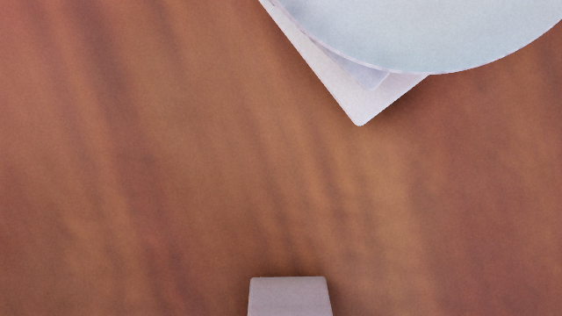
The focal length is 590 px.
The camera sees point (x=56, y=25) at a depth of 10cm.
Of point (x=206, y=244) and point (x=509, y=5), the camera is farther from point (x=206, y=244).
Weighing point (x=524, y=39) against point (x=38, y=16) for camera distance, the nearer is point (x=524, y=39).
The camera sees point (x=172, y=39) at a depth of 10cm.
